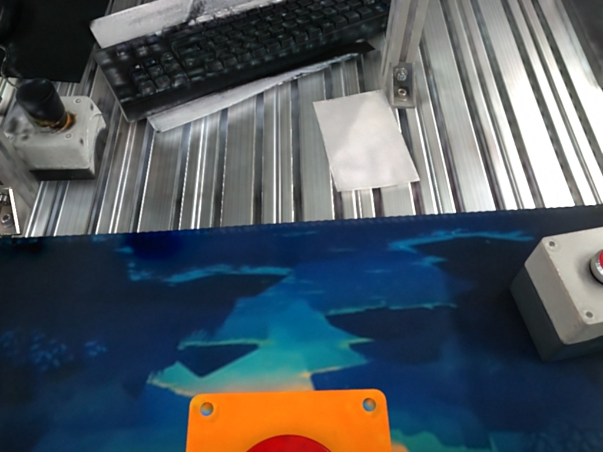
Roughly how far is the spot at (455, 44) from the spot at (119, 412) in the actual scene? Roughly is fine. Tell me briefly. I get 22 in.
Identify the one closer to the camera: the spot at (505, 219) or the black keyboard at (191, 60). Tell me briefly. I'd say the spot at (505, 219).
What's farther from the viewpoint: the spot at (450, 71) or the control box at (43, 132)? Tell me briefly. The more distant is the spot at (450, 71).
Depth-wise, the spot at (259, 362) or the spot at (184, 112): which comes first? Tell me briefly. Pretty sure it's the spot at (259, 362).
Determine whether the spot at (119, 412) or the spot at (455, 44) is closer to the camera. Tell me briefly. Going with the spot at (119, 412).
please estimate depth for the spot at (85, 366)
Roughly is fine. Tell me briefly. Somewhere near 18 in.
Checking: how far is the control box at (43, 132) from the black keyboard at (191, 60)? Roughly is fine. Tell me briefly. Somewhere around 7 in.
